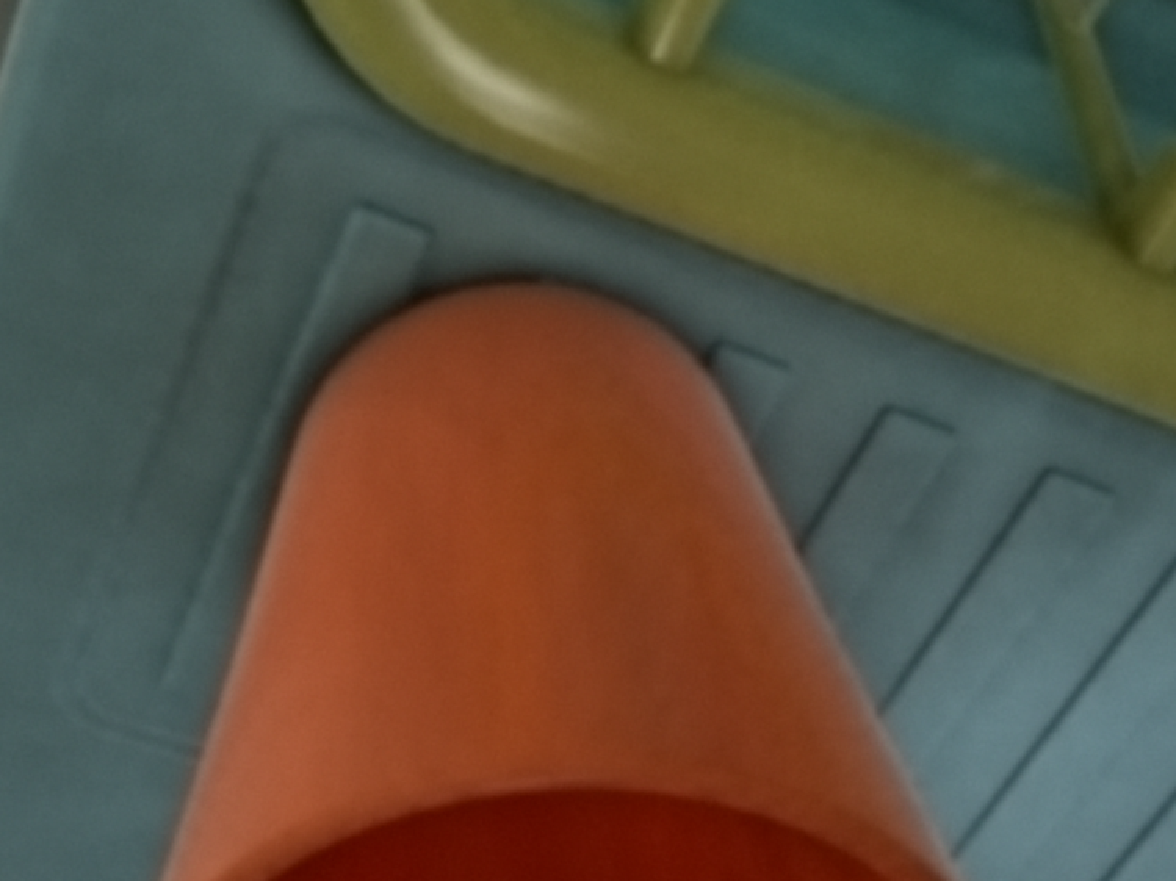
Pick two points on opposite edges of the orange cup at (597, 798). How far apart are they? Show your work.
True span ≈ 3.3 cm
Edge pixels: (189, 798), (919, 798)
Span in pixels = 919 - 189 = 730 px
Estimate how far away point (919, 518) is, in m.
0.130
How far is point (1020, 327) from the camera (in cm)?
11.3
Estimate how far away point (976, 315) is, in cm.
11.3
